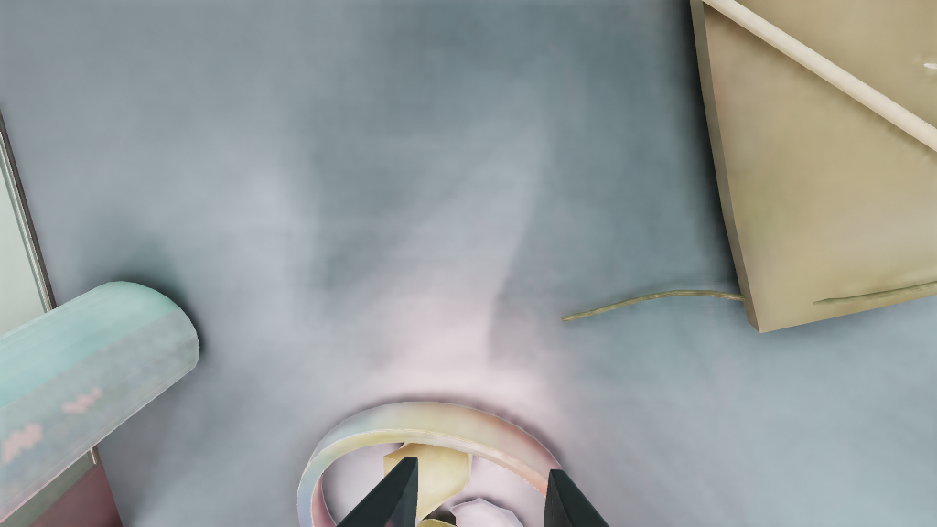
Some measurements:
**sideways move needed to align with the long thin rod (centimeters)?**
Right by 5.2 centimetres

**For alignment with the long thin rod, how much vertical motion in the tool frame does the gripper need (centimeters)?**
Up by 9.2 centimetres

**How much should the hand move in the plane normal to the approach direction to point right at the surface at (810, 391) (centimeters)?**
Right by 9.1 centimetres / up by 0.5 centimetres

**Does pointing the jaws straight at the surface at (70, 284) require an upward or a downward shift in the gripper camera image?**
Up

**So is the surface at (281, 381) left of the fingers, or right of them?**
Left

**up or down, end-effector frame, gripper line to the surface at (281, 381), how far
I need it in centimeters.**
Up by 0.3 centimetres

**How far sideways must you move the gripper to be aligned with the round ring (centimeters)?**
Left by 0.8 centimetres

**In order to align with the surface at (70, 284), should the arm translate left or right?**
Left

